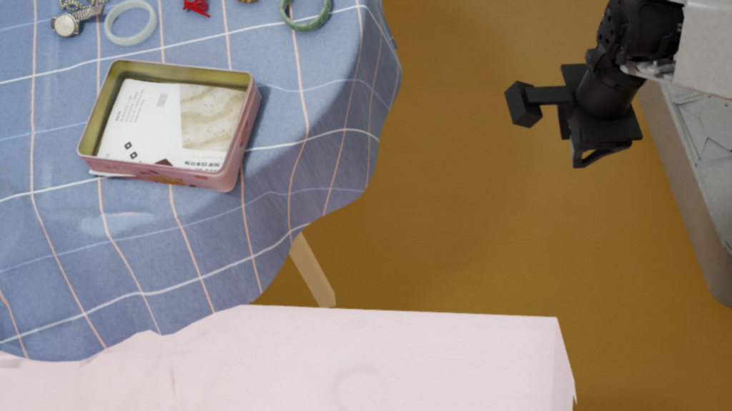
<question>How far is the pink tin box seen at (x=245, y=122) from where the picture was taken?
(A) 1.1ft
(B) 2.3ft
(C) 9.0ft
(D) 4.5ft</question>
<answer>D</answer>
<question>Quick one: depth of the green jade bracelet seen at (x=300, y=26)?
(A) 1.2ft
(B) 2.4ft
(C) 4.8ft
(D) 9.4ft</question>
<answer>C</answer>
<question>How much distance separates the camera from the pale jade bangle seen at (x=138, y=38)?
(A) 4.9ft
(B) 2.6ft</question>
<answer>A</answer>
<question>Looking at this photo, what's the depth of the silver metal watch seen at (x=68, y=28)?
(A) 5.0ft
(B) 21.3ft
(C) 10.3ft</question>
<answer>A</answer>
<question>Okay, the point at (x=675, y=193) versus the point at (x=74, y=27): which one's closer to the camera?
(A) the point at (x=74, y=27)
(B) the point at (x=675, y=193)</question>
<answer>A</answer>
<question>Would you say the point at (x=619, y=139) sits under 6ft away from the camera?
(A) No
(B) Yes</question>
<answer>B</answer>
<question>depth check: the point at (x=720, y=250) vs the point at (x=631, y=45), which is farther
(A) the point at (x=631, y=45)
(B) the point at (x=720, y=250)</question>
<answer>B</answer>
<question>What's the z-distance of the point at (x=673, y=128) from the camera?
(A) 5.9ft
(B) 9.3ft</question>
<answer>A</answer>
